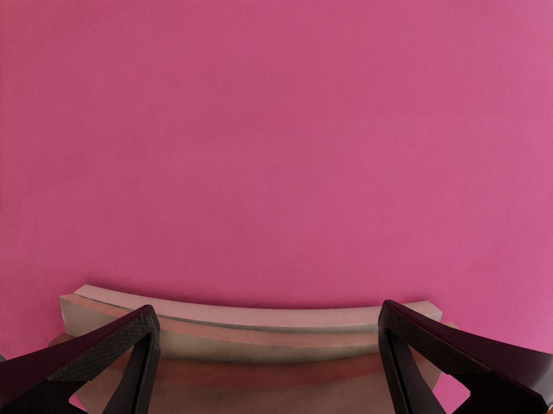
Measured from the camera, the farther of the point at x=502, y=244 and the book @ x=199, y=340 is the point at x=502, y=244.
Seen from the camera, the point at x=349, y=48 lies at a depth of 0.117 metres.
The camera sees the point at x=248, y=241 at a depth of 0.130 metres.
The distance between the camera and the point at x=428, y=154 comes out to 0.128 metres.
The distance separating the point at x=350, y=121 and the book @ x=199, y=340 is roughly 0.139 metres.
